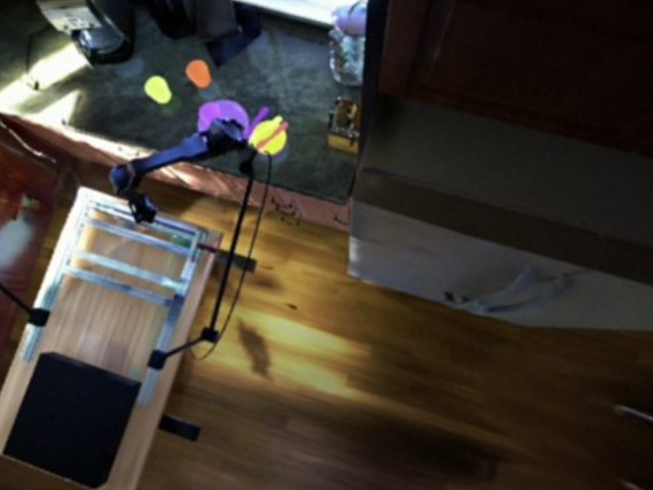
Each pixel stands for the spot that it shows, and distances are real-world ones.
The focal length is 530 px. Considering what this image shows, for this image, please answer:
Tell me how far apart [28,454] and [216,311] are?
89.6cm

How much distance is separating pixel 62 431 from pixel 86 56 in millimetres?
1308

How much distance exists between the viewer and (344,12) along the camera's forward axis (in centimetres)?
160.4

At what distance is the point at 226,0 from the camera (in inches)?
68.29

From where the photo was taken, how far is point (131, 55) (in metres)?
1.971

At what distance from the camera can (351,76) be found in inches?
74.98

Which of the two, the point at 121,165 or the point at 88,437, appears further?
the point at 88,437

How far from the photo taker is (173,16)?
77.06 inches

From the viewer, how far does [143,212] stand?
1.826m

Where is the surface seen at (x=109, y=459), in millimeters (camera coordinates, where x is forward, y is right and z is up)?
(1805, -746, -735)

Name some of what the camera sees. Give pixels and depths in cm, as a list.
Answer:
- kitchen appliance (106, 36): 185.1 cm

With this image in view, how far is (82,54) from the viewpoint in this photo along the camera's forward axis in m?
1.824

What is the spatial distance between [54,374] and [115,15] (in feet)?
4.163

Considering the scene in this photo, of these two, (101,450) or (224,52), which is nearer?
(101,450)

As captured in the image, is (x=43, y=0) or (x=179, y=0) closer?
(x=43, y=0)

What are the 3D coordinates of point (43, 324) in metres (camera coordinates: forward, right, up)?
(1.897, -1.028, -0.288)

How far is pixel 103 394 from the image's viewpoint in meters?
1.812

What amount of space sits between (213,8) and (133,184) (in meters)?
0.682
